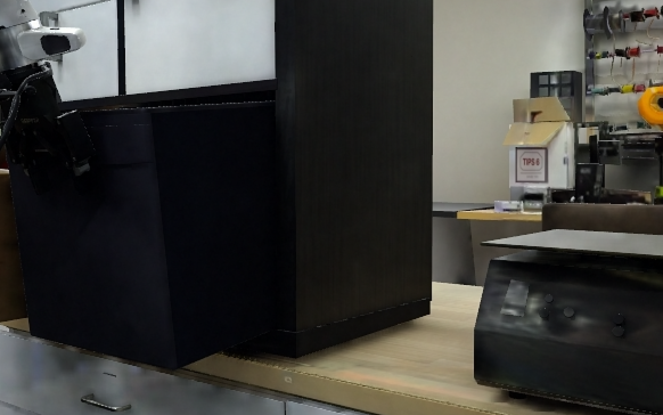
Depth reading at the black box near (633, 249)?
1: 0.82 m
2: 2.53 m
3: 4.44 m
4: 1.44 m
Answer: 1
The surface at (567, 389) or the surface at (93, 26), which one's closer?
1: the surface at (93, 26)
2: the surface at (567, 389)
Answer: 2
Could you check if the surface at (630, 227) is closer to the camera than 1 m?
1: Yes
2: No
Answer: 2
